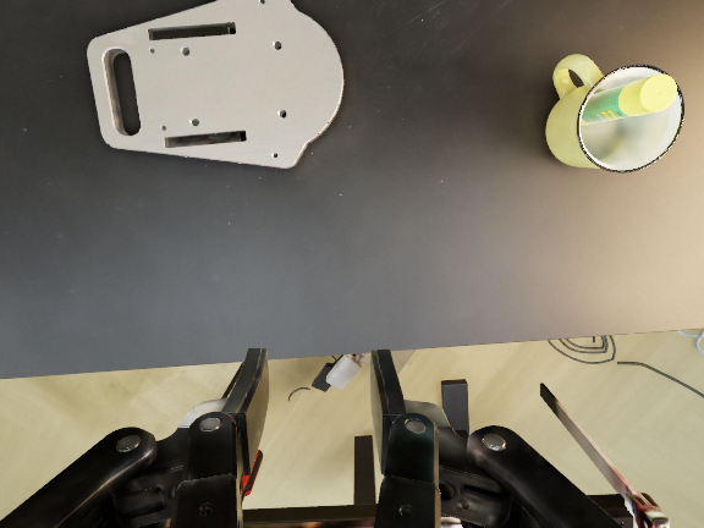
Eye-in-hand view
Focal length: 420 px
Q1. depth of the spot at column 406, row 205
A1. 0.506 meters

Q2. What distance separates the spot at column 392, row 477 from the camera?
A2. 0.087 meters

Q3. How far into the scene is the spot at column 518, row 284, counting from the camera?
A3. 0.527 meters

Q4. Distance between the spot at column 518, row 284 and the spot at column 630, row 298 please
A4. 0.137 meters

